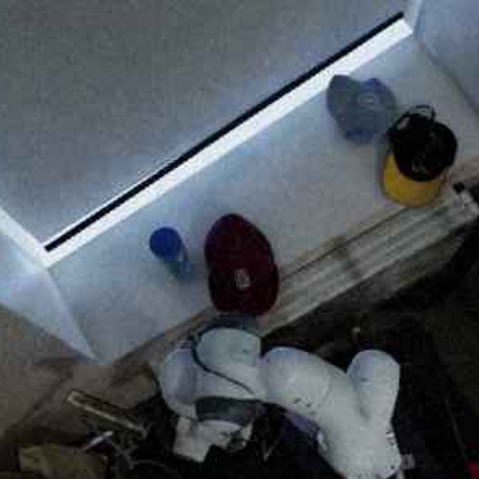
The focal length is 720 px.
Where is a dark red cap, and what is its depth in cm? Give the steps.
Position in the image: (233, 259)
Edges: (208, 270), (273, 261)
Size in the image = √((273 - 208)² + (270 - 261)²) = 66 px
Real size ≈ 17.3 cm
Depth = focal length × real size / size in the image = 720 × 17.3 / 66 = 188.7 cm
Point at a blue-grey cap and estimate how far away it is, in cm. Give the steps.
Position in the image: (357, 109)
Edges: (325, 106), (397, 115)
Size in the image = √((397 - 325)² + (115 - 106)²) = 73 px
Real size ≈ 19.7 cm
Depth = focal length × real size / size in the image = 720 × 19.7 / 73 = 194.3 cm
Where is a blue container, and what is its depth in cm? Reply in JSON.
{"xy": [175, 271], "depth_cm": 182.9}
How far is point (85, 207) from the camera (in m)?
1.901
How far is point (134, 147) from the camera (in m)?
1.768
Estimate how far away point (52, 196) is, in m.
1.748
